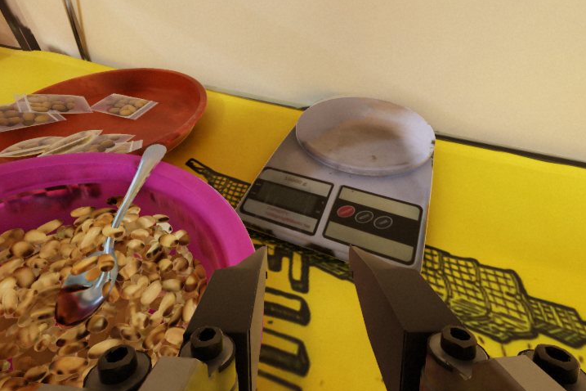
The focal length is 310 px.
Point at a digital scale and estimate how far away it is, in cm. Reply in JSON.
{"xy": [345, 155], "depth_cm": 30.4}
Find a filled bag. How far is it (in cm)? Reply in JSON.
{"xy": [71, 102], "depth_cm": 41.7}
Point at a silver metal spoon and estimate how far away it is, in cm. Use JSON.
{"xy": [82, 296], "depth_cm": 17.9}
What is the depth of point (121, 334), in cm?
17.2
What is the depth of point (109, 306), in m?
0.189
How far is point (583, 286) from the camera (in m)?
0.229
